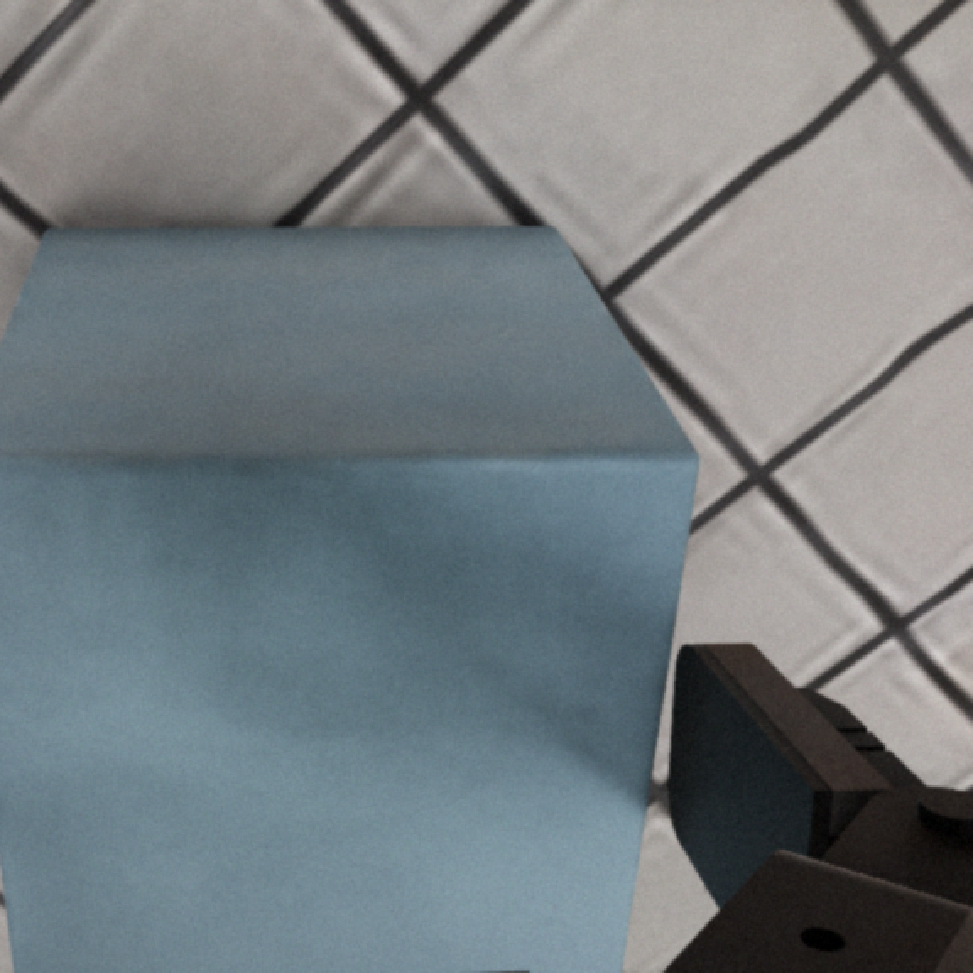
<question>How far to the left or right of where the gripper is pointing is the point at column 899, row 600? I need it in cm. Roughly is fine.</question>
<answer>right 10 cm</answer>
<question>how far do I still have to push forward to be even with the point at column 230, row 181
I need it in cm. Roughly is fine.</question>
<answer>5 cm</answer>
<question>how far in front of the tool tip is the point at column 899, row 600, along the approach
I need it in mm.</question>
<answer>62 mm</answer>
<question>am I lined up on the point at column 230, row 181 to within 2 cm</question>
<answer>no</answer>
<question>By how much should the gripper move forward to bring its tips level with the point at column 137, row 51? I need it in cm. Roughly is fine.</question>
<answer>4 cm</answer>
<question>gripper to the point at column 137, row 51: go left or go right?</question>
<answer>left</answer>
